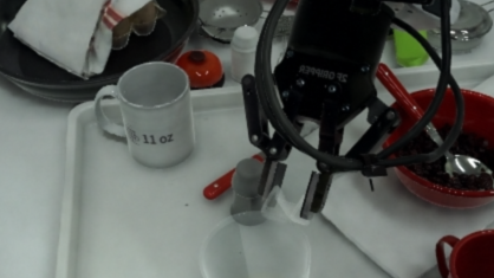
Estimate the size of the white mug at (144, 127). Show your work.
True size ≈ 11.9 cm
Endpoints: (138, 65), (148, 167)
Size in the image = √((148 - 138)² + (167 - 65)²) = 102 px
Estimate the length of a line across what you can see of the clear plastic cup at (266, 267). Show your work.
True size ≈ 8.0 cm
Endpoints: (199, 267), (309, 267)
Size in the image = 309 - 199 = 110 px
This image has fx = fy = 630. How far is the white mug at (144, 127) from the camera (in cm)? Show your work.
Depth = focal length × true size / size in the image = 630 × 11.9 / 102 = 73.5 cm
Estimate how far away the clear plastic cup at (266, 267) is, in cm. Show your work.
Depth = focal length × true size / size in the image = 630 × 8.0 / 110 = 45.8 cm
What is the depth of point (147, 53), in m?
0.902
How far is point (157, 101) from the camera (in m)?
0.766
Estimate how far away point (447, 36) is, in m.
0.350
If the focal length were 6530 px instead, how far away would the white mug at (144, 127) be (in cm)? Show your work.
Depth = focal length × true size / size in the image = 6530 × 11.9 / 102 = 761.8 cm
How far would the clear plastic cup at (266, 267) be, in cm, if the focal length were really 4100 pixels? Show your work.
Depth = focal length × true size / size in the image = 4100 × 8.0 / 110 = 298.2 cm
